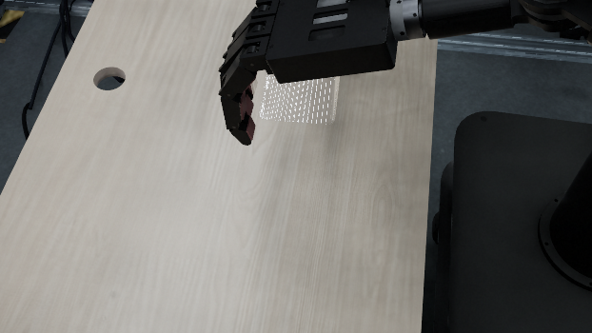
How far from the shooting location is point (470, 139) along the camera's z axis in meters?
1.328

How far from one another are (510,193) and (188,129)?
59.7cm

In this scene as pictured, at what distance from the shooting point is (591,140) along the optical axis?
1.330 m

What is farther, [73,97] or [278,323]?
[73,97]

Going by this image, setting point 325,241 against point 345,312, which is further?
point 325,241

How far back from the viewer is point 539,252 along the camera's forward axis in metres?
1.189

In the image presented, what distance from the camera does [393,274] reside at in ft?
3.009

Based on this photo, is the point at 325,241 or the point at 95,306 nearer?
the point at 95,306

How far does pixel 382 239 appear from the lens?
3.110 ft

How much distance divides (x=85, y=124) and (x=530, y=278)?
0.763 metres

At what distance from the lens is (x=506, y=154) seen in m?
1.308

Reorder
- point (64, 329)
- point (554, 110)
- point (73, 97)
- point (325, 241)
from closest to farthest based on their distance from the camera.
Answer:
1. point (64, 329)
2. point (325, 241)
3. point (73, 97)
4. point (554, 110)

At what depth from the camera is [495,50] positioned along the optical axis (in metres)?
2.003

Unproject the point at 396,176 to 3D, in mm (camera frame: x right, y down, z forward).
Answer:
(146, 15, 1008)

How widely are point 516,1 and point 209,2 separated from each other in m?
0.671

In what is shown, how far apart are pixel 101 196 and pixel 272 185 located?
0.796 ft

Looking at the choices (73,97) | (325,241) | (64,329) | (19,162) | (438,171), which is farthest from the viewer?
(438,171)

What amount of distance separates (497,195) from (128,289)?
0.689m

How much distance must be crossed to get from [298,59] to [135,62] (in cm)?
49.4

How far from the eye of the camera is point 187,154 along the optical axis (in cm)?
102.6

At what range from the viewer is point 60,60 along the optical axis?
1981 mm

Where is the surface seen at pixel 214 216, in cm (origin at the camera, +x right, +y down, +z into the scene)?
(-11.3, 6.9, 96.5)

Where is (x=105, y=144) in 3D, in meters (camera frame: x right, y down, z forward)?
(-0.284, -0.033, 1.035)
